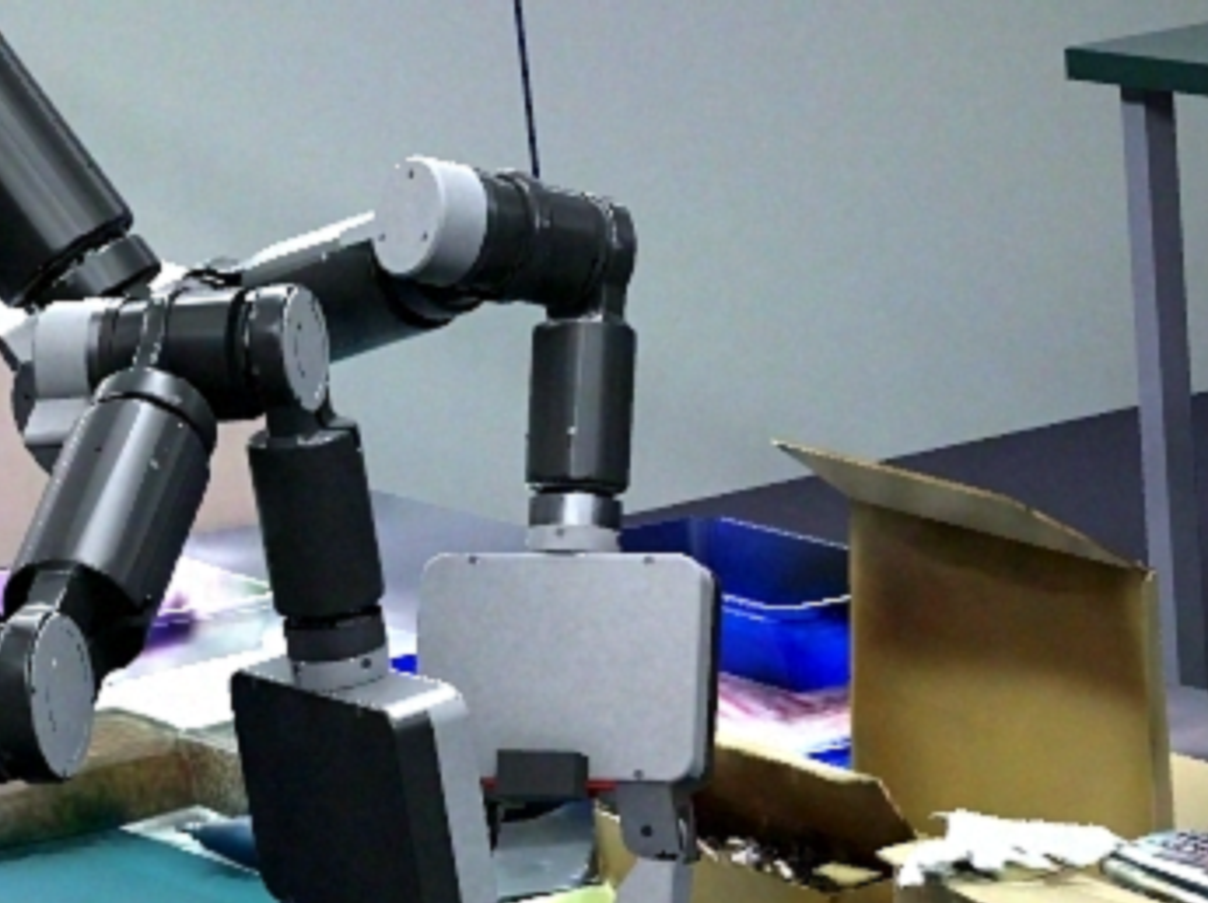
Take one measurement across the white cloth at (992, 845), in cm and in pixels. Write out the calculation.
Real size ≈ 11.1 cm
Edge pixels: (913, 850), (1120, 839)
Apparent size = √((1120 − 913)² + (850 − 839)²) = 207 px
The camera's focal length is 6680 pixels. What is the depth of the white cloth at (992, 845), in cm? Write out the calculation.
Distance = focal length × real size / apparent size = 6680 × 11.1 / 207 = 358.2 cm
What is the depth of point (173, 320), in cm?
297.9
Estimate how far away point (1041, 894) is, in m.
3.398
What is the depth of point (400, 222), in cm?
324.0
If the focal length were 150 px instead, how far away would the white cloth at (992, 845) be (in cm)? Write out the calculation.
Distance = focal length × real size / apparent size = 150 × 11.1 / 207 = 8.0 cm
